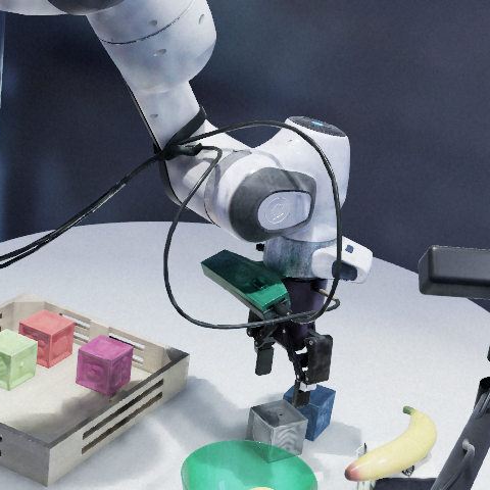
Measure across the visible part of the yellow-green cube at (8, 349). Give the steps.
Physical size ≈ 7.4 cm
Edges: (0, 332), (24, 381)
Size in pixels = √((24 - 0)² + (381 - 332)²) = 55 px
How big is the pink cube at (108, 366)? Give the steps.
Physical size ≈ 8.0 cm
Edges: (77, 354), (130, 375)
Size in pixels = √((130 - 77)² + (375 - 354)²) = 57 px
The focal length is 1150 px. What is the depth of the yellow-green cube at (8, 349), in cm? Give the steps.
Depth = focal length × physical size / size in pixels = 1150 × 7.4 / 55 = 154.7 cm
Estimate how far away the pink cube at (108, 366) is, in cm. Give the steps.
Depth = focal length × physical size / size in pixels = 1150 × 8.0 / 57 = 161.4 cm
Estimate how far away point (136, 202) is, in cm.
250.2
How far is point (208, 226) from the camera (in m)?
2.142
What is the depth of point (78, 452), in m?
1.370
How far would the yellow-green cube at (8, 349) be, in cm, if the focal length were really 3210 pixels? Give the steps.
Depth = focal length × physical size / size in pixels = 3210 × 7.4 / 55 = 431.9 cm
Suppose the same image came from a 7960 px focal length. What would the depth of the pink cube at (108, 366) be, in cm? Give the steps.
Depth = focal length × physical size / size in pixels = 7960 × 8.0 / 57 = 1117.2 cm
